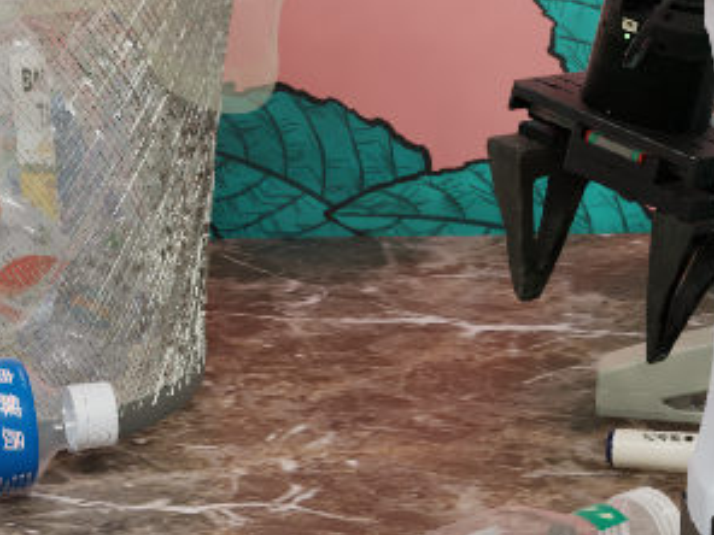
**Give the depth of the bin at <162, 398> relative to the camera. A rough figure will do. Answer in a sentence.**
The camera's distance to the bin at <162, 398> comes out to 166 centimeters.

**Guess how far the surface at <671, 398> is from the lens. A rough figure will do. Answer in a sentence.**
The surface at <671, 398> is at a depth of 168 centimeters.

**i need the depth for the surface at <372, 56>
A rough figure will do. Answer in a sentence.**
The surface at <372, 56> sits 193 centimeters from the camera.

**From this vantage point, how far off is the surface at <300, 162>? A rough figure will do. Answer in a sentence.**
Along the camera's viewing axis, the surface at <300, 162> is 195 centimeters out.

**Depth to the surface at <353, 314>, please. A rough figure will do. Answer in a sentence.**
Looking through the camera, the surface at <353, 314> is about 180 centimeters away.

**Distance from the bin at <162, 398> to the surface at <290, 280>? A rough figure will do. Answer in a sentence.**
The straight-line distance between the surface at <290, 280> and the bin at <162, 398> is 21 centimeters.

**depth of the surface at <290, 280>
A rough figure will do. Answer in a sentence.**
Relative to the camera, the surface at <290, 280> sits at a depth of 185 centimeters.

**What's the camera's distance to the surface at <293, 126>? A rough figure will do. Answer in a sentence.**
The distance from the camera to the surface at <293, 126> is 194 centimeters.

